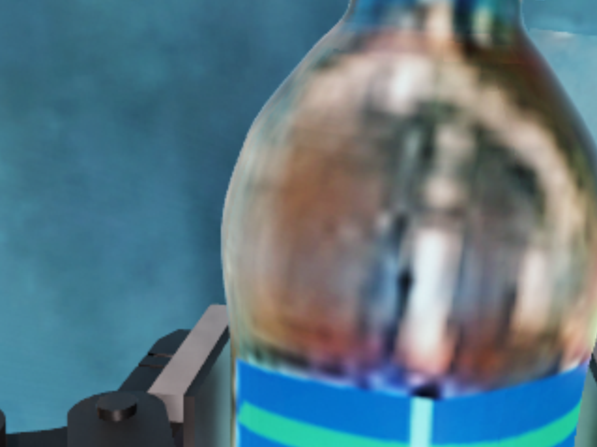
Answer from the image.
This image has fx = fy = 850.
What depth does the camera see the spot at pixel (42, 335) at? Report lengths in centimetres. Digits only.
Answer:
20.8
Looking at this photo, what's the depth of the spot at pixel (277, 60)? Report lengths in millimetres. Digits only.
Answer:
193
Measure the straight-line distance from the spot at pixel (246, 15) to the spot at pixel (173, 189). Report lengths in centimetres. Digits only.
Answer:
4.3
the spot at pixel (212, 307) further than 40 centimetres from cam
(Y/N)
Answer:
N
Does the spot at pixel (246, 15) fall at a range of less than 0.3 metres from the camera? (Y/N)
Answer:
Y
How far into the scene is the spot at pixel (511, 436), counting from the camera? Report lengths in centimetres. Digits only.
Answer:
11.2
